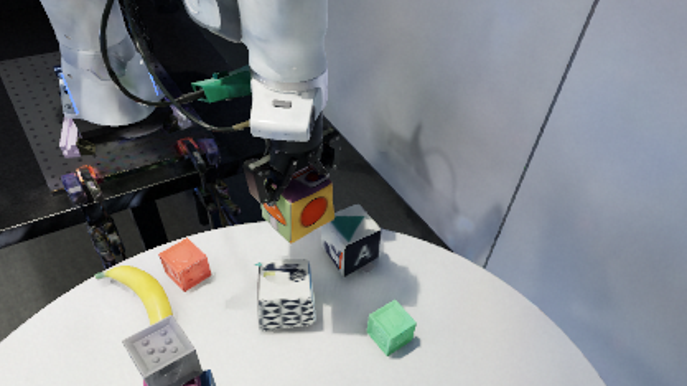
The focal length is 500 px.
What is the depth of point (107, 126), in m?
0.935
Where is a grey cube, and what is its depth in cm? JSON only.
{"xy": [155, 345], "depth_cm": 52.3}
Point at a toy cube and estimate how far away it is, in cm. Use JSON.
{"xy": [346, 249], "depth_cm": 82.3}
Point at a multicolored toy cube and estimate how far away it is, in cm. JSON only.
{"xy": [302, 200], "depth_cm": 67.8}
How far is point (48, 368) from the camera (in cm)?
70.7
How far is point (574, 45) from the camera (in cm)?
117.6
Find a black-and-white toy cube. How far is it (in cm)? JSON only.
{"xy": [284, 289], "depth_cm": 74.3}
